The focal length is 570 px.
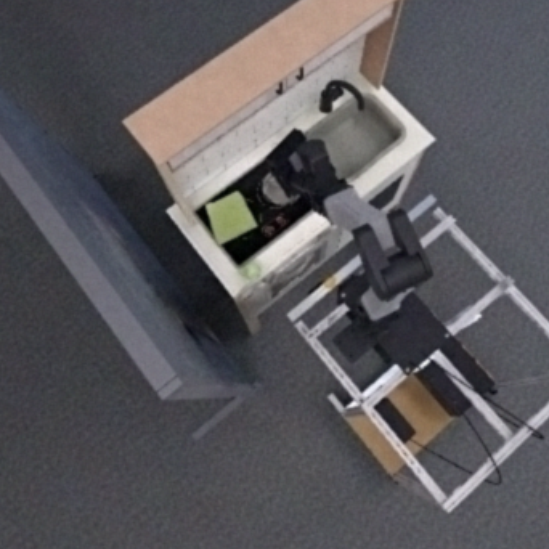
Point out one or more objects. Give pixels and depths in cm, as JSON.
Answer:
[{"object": "green cloth", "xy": [230, 219], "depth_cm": 137.5}, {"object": "oven door", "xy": [262, 296], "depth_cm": 156.6}]

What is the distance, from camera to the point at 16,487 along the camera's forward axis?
6.265 feet

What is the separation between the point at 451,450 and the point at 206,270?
101.9cm

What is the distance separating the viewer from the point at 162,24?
232.3 cm

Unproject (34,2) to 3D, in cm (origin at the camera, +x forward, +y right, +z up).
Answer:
(236.9, -101.1, 114.6)

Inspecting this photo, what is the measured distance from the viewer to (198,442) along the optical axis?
1.924 m

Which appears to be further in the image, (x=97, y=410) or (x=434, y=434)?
(x=97, y=410)

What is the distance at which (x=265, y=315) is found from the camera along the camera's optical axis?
2.017 m

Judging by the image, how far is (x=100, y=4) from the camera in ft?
7.734

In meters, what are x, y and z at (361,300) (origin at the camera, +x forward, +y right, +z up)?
(1.147, 0.175, -0.052)

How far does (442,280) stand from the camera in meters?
2.027

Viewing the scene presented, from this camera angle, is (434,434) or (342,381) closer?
(342,381)

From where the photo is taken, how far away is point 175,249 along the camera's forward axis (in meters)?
2.085

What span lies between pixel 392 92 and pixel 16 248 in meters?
1.536

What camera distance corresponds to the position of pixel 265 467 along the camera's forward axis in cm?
189.8

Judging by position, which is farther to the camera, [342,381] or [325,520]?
[325,520]

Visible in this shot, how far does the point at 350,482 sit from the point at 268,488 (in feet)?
0.858

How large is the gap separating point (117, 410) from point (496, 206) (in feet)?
4.973
